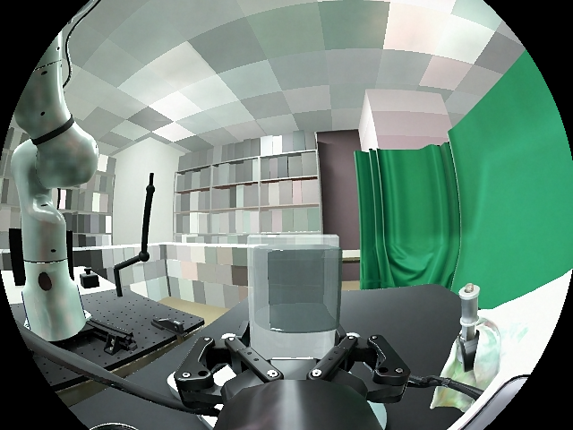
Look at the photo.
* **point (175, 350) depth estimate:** 282 mm
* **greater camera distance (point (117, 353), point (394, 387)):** point (117, 353)
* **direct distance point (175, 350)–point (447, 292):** 749 mm
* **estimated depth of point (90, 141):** 226 mm
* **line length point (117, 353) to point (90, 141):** 390 mm
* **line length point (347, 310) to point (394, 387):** 456 mm
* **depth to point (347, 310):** 489 mm
